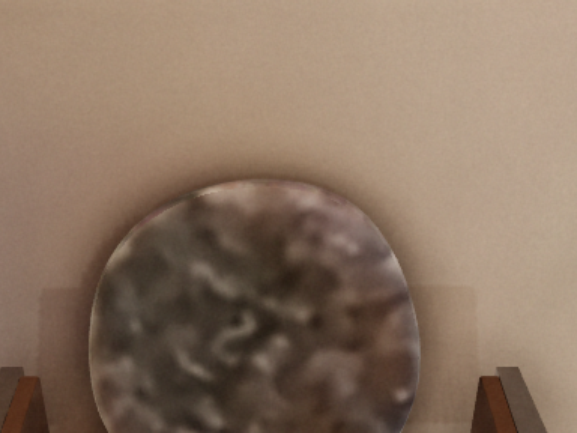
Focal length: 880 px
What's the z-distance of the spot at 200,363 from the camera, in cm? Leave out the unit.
16.4

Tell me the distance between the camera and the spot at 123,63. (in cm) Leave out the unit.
16.2

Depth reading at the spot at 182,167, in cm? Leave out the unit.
16.6

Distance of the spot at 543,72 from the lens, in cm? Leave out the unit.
16.5

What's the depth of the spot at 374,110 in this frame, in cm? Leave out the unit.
16.5

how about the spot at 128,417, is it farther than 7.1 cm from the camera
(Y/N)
Y

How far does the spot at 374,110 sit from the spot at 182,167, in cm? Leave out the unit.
3.7

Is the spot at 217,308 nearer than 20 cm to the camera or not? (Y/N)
Y

